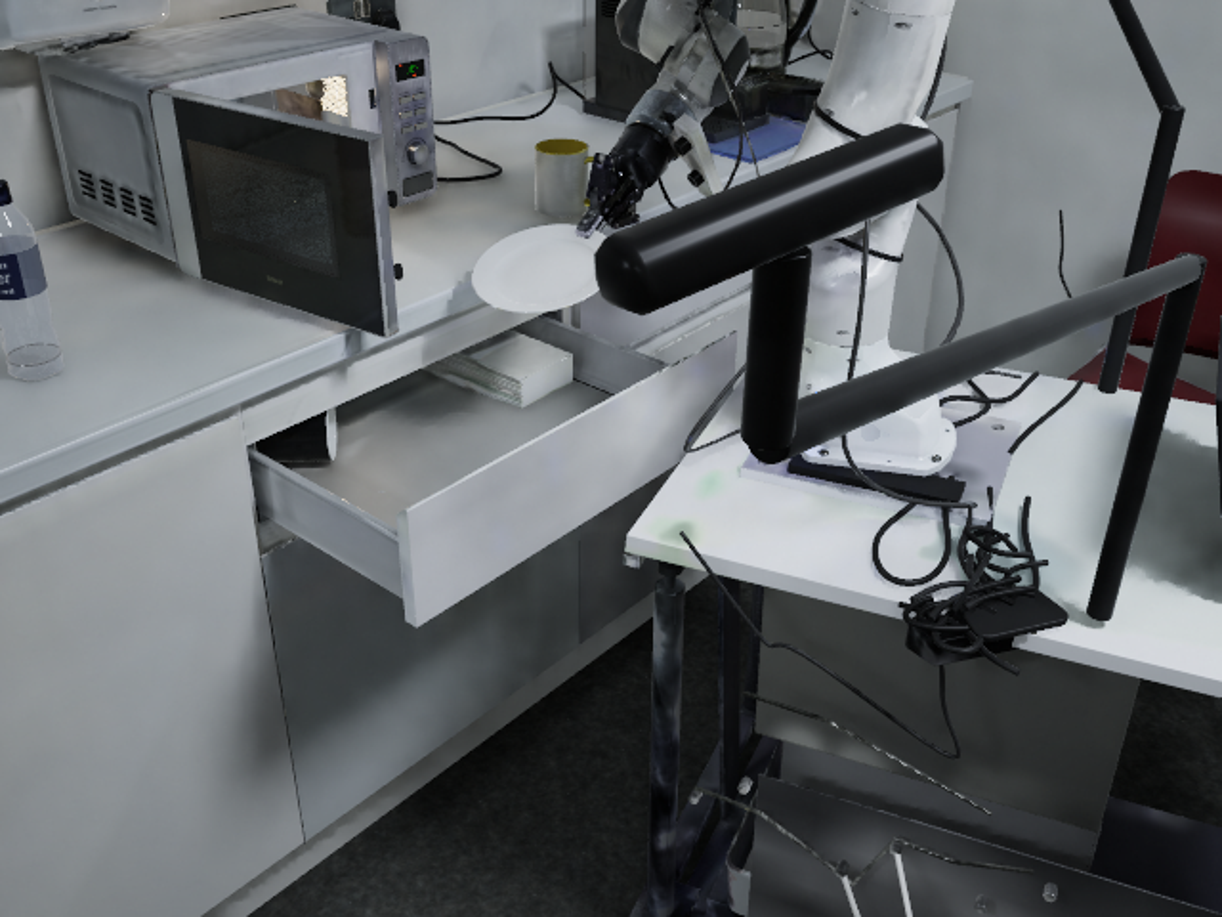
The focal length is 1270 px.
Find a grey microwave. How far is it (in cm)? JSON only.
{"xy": [233, 127], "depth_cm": 150.1}
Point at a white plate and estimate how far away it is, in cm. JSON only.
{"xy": [556, 272], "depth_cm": 162.2}
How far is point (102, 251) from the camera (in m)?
1.769
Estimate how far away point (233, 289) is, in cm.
163.2
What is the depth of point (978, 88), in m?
2.654
